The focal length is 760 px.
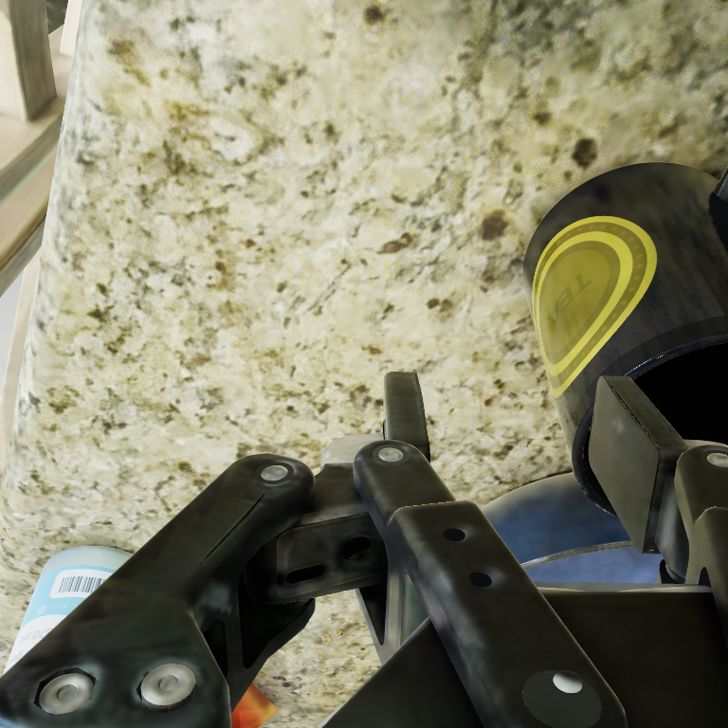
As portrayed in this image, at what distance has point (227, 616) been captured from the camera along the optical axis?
0.328 ft

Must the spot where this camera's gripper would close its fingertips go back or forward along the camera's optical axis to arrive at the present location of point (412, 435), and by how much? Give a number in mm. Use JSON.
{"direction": "back", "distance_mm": 35}

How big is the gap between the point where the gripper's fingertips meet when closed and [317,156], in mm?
138

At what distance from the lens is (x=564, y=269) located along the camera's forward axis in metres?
0.254

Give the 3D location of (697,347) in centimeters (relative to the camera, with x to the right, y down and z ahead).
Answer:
(8.7, -0.4, 19.8)

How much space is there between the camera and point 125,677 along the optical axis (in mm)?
78

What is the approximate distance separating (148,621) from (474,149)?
21.9 centimetres

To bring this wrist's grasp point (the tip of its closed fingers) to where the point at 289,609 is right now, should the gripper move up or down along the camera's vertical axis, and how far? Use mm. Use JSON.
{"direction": "down", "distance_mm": 28}

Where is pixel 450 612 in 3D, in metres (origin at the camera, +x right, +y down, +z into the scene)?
(0.009, 0.027, 0.082)

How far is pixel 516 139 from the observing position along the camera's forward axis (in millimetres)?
264

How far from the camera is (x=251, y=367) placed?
33.3 cm

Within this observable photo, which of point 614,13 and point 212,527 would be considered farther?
point 614,13

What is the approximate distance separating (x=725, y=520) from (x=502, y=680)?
44 mm

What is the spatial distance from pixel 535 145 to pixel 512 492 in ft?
0.558

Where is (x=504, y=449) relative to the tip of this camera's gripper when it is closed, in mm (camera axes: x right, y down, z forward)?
(37, 31, 197)

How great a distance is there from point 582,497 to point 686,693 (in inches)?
10.28

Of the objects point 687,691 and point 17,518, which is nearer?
point 687,691

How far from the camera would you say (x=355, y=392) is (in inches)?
13.52

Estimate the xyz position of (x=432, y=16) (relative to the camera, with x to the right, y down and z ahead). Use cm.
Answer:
(2.1, -10.9, 23.8)

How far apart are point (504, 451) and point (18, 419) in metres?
0.233

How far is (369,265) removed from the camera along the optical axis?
0.980 feet

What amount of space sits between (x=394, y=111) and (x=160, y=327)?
0.134m

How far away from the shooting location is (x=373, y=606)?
122mm

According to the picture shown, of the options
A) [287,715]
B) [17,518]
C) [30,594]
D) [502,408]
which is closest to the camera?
[502,408]

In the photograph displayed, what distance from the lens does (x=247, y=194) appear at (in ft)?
0.914

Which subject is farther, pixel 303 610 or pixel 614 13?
pixel 614 13

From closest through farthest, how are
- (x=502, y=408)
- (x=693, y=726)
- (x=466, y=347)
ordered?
(x=693, y=726)
(x=466, y=347)
(x=502, y=408)
